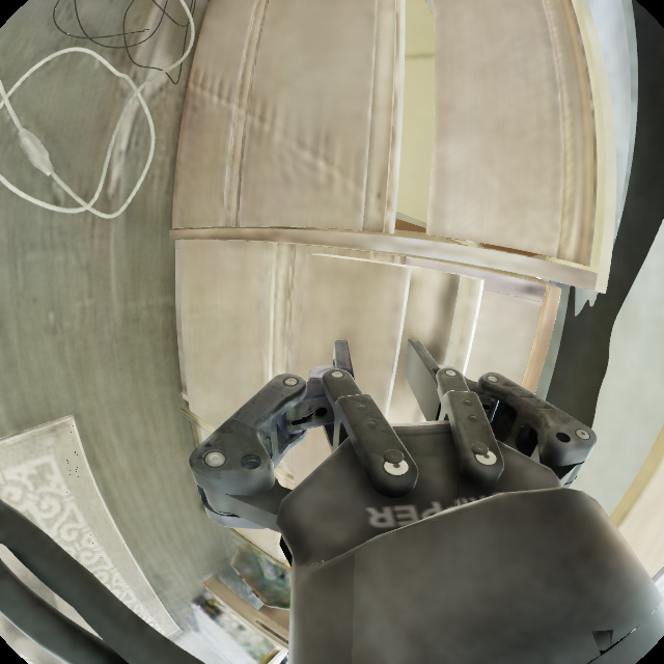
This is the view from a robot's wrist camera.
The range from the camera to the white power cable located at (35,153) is 27.2cm.
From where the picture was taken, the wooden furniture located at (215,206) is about 49.1cm away.
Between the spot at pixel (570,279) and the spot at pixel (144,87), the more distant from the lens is the spot at pixel (144,87).
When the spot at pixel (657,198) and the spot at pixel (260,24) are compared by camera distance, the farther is the spot at pixel (260,24).
